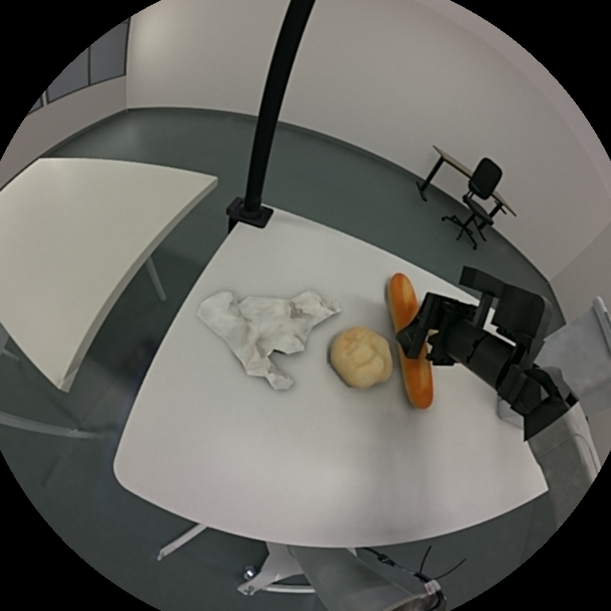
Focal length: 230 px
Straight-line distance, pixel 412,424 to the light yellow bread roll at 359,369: 148 mm.
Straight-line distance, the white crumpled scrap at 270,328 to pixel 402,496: 340 mm.
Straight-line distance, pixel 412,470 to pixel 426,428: 78 mm.
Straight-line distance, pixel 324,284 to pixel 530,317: 335 mm.
